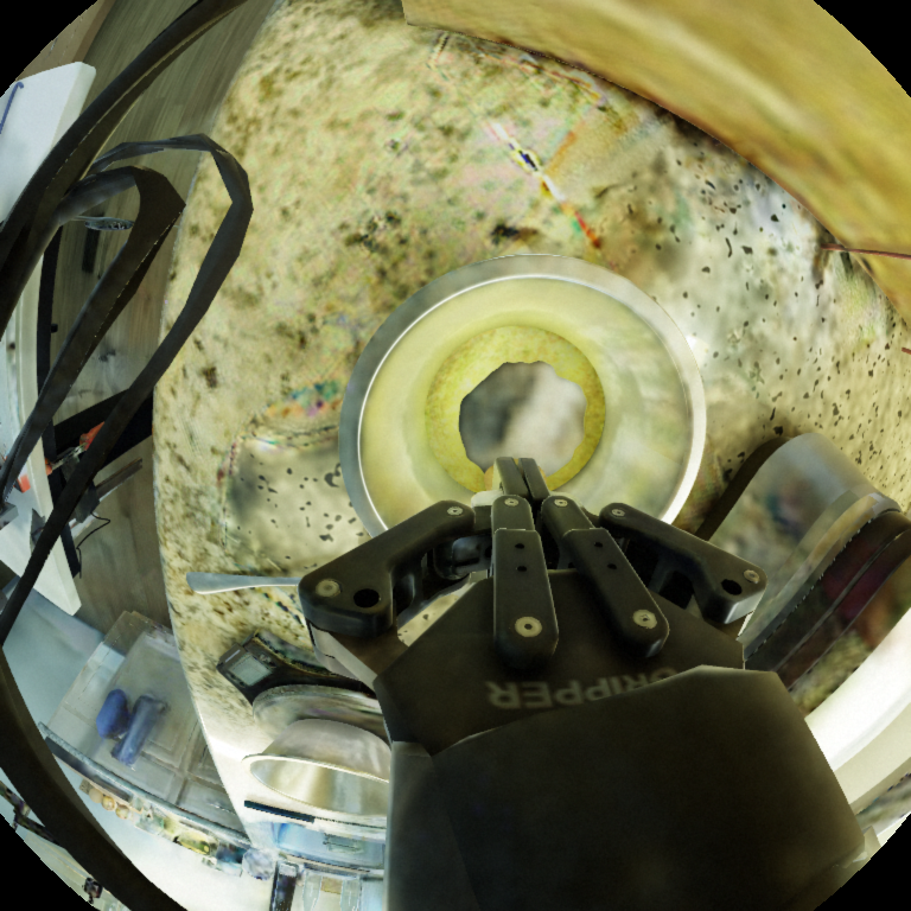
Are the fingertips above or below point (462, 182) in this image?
Below
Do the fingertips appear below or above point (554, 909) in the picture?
Above
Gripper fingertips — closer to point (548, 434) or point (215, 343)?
point (548, 434)
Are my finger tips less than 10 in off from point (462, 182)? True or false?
True
